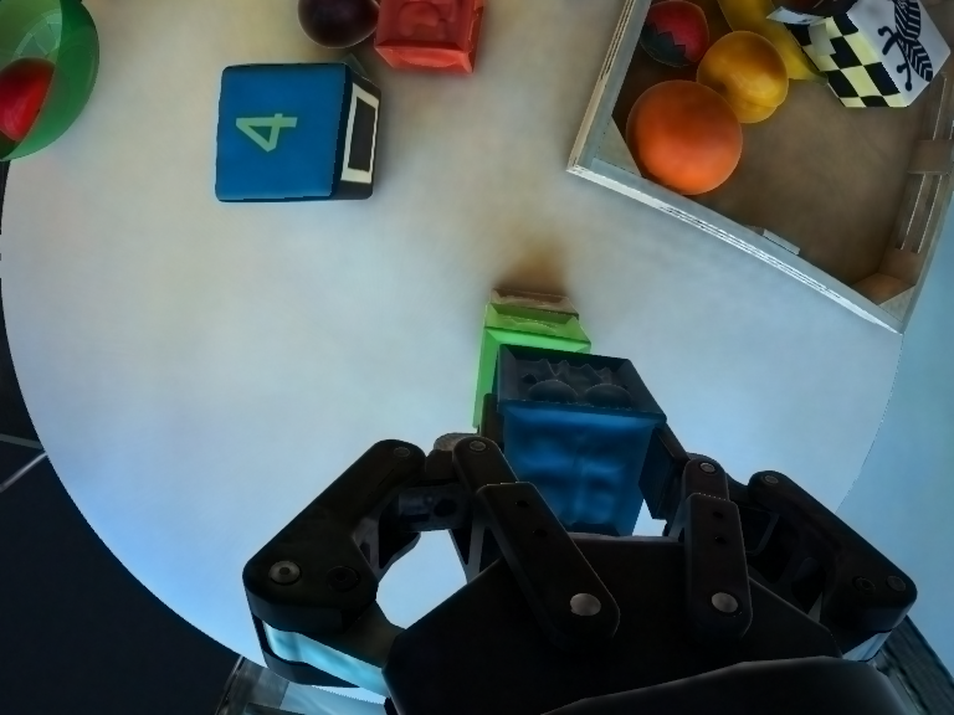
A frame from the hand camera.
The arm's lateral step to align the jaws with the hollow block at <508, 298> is 20 millimetres to the left.
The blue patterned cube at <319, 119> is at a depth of 232 millimetres.
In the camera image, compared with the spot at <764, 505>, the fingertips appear higher.
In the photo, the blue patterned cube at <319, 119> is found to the left of the gripper.
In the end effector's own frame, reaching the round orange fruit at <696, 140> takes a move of 80 millimetres to the right, 113 millimetres up and 106 millimetres forward.
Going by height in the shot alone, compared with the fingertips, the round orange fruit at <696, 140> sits higher.
